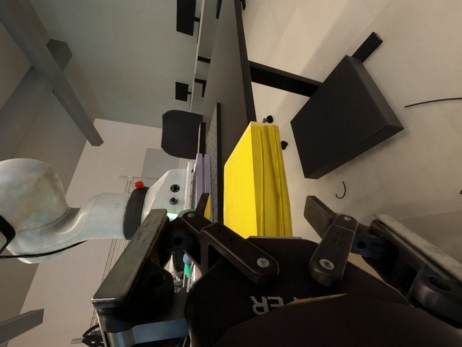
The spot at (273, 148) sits 10 cm from the gripper's fingertips.
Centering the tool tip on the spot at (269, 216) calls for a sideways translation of 2 cm to the right.
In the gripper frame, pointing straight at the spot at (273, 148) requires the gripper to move up.
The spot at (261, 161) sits 22 cm from the camera.
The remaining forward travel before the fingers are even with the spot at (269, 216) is 2 cm.
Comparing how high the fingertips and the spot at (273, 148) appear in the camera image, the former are lower.
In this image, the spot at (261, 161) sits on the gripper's right.
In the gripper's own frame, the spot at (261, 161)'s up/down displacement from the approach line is 2 cm up.
